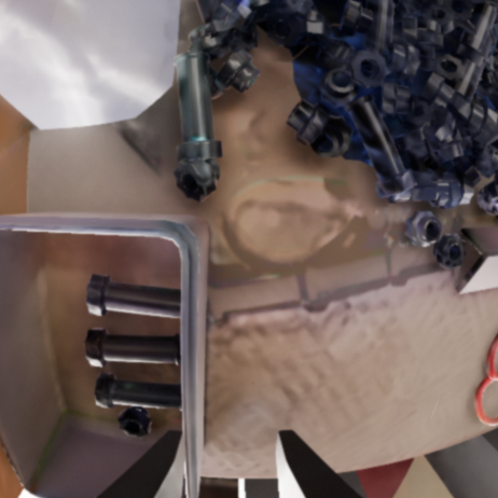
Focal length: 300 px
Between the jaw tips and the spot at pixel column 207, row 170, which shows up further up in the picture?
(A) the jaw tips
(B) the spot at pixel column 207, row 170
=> (B) the spot at pixel column 207, row 170
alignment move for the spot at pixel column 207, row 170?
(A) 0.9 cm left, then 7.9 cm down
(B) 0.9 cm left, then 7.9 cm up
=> (B) 0.9 cm left, then 7.9 cm up
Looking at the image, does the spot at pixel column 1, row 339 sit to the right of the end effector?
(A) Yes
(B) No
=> (B) No
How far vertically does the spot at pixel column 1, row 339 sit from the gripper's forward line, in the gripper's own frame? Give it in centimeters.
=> 1.0 cm up.
